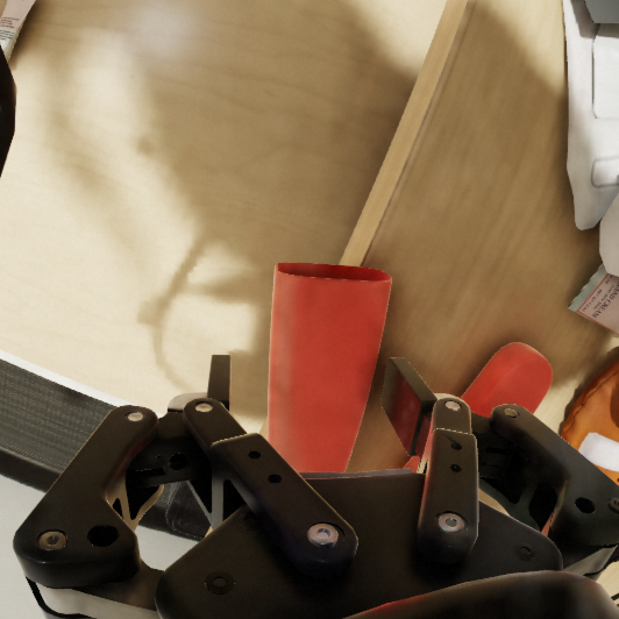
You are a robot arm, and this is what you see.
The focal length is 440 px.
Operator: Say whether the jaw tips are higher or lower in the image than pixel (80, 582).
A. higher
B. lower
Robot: A
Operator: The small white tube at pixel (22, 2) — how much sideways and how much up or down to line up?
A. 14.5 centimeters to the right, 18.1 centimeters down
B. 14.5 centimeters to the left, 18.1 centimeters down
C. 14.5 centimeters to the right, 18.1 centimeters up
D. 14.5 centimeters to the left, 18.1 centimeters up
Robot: D
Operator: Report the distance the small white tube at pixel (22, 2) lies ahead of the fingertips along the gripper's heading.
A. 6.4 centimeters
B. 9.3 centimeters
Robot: A
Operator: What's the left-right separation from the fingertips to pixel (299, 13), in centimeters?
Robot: 0.4 centimeters to the right
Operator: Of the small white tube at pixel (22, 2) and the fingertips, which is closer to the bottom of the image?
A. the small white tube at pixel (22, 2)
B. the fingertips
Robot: B
